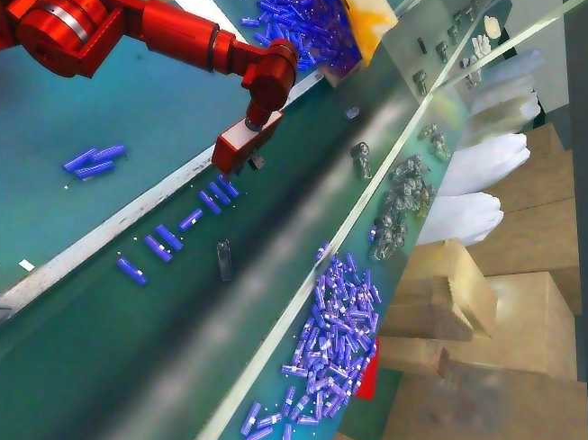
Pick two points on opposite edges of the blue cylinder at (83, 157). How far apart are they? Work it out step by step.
Actual size ≈ 6.9 cm
Edge pixels: (64, 169), (97, 150)
Apparent size = √((97 - 64)² + (169 - 150)²) = 38 px
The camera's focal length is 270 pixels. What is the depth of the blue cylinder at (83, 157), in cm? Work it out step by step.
Distance from the camera = focal length × actual size / apparent size = 270 × 6.9 / 38 = 49.0 cm
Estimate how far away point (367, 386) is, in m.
1.195
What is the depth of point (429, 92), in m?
1.576
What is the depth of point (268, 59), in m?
0.366
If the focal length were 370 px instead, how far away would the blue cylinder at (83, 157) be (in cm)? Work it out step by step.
Distance from the camera = focal length × actual size / apparent size = 370 × 6.9 / 38 = 67.2 cm
